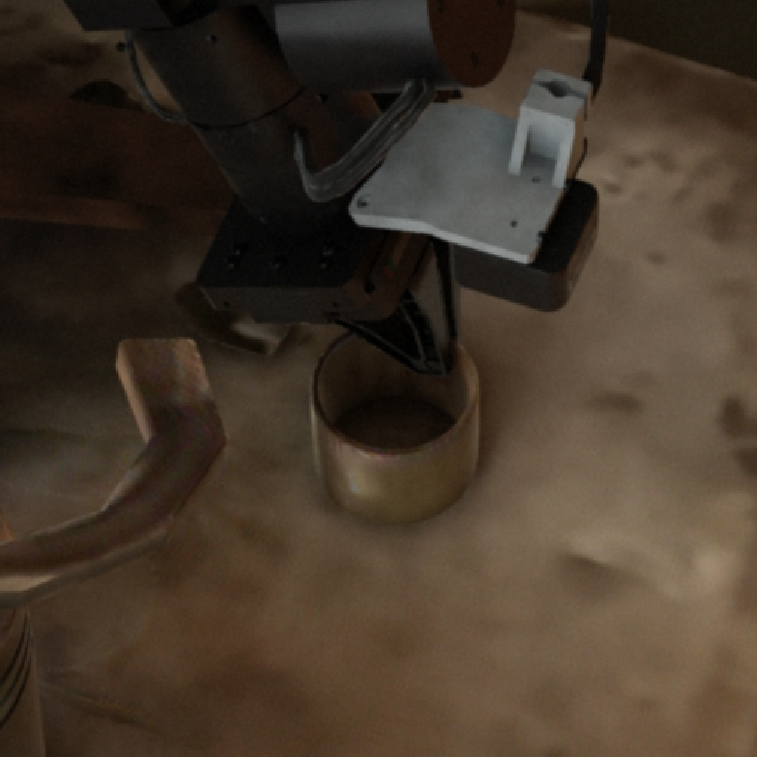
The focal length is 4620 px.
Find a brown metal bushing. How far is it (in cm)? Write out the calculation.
Location: (390, 480)
Opposite edges: (312, 428), (479, 428)
Size in the image = 479 - 312 = 167 px
True size ≈ 5.9 cm
Distance = focal length × true size / size in the image = 4620 × 5.9 / 167 = 163.2 cm
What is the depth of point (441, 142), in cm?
156.7
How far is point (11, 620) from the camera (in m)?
1.475
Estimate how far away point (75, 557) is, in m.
1.402
